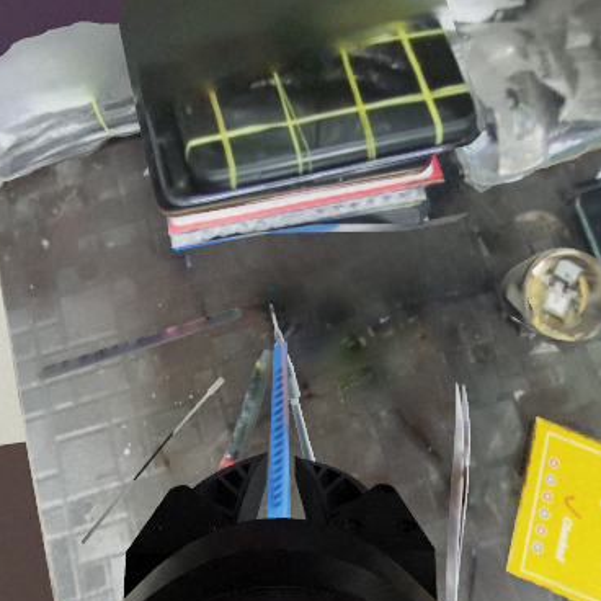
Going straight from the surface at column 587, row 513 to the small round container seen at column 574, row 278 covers 146 mm.
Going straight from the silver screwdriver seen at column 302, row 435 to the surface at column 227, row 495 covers 84 mm.
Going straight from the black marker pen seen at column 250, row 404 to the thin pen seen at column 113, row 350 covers 97 mm.
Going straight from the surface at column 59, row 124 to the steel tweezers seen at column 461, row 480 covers 341 mm.
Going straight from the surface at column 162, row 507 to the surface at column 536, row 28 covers 293 mm.
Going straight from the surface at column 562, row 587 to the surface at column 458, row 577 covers 62 mm.
